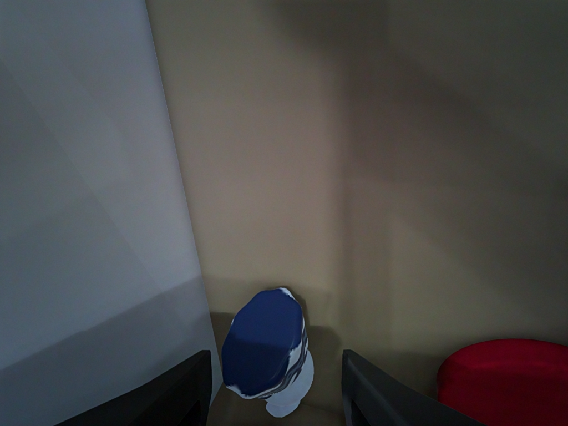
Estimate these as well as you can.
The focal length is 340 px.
Query: How far is the spot at <96, 124> from where the picture was taken?
Result: 6.9 cm
Query: Check: the figurine seen at <278, 326> nearer than 4.1 cm to camera?
Result: No
Query: What depth would a depth sensor at the camera report for the spot at <313, 48>?
Result: 6.7 cm
Query: So how far away from us is the spot at <353, 339> in this picture?
Result: 10.8 cm
Query: The figurine seen at <278, 326> from the spot at <96, 124>, distance?
Result: 6.7 cm
